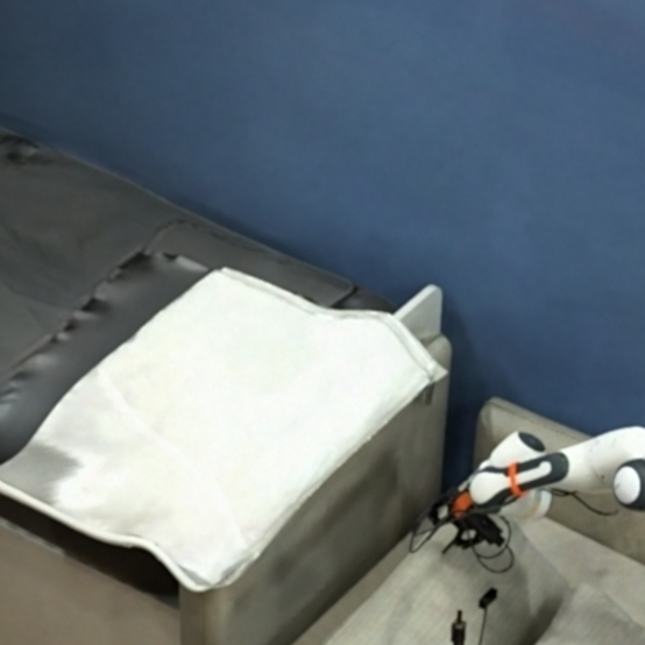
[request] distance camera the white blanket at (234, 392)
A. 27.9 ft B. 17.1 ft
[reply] B
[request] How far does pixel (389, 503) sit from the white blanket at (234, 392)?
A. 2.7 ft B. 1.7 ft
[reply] B
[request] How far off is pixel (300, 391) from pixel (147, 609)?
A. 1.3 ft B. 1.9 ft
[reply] B
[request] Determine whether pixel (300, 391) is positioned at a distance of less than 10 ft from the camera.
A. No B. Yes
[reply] A
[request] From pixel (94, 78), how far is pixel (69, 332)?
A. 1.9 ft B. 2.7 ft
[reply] B
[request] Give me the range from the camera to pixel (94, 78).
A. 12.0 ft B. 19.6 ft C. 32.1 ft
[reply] B
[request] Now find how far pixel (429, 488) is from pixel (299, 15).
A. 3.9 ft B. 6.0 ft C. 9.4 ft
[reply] A
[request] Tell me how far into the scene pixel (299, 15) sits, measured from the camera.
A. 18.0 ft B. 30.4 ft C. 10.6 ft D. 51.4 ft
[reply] A
